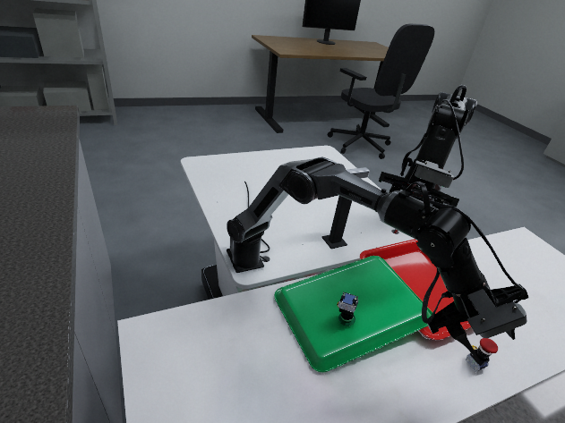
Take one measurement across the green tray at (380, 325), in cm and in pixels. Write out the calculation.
Actual size ≈ 30.8 cm
Edge pixels: (293, 334), (405, 283)
Apparent size = √((405 - 293)² + (334 - 283)²) = 123 px
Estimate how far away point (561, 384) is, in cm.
69.2
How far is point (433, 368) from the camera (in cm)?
79.8
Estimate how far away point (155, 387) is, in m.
0.686
